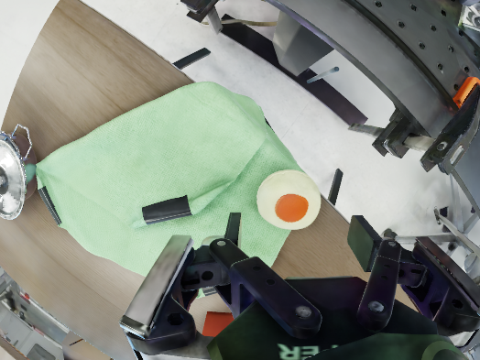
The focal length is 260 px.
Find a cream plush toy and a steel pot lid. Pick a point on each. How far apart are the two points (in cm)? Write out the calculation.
Cream plush toy: at (283, 189), depth ≈ 19.9 cm
Steel pot lid: at (9, 179), depth ≈ 20.1 cm
Offset across the image ≈ 30.3 cm
Depth offset = 20.1 − 19.9 = 0.2 cm
Total distance = √(offset across the image² + depth offset²) = √(30.3² + 0.2²) = 30.3 cm
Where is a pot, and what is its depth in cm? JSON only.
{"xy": [28, 157], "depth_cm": 20.6}
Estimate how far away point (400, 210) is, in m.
1.003
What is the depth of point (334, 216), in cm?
24.4
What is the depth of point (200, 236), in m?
0.255
